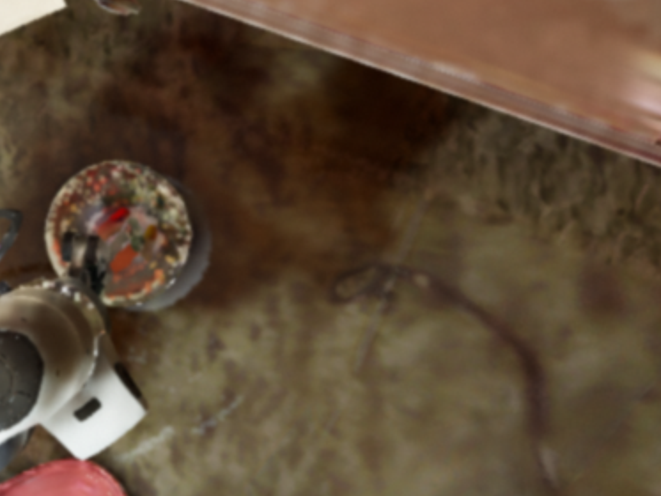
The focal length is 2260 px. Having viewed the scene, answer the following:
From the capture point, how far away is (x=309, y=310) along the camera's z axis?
1.920 m

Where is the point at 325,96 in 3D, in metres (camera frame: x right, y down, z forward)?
(-0.005, -0.129, 1.927)

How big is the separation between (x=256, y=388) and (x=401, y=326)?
13.4cm

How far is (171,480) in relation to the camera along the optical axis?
192.3 cm

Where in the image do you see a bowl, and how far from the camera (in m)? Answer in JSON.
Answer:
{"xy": [140, 192], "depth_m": 1.924}

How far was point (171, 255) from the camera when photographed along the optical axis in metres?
1.918

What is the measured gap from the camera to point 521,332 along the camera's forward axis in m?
1.903

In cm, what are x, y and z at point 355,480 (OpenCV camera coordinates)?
(2.1, 19.6, 190.9)

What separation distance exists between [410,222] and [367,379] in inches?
5.43

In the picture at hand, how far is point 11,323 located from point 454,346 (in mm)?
518

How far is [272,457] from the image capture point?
1916 millimetres

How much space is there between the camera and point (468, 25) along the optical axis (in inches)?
42.42

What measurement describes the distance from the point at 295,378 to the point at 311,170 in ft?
0.578

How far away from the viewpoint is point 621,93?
1.122 metres

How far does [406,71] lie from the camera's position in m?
1.367
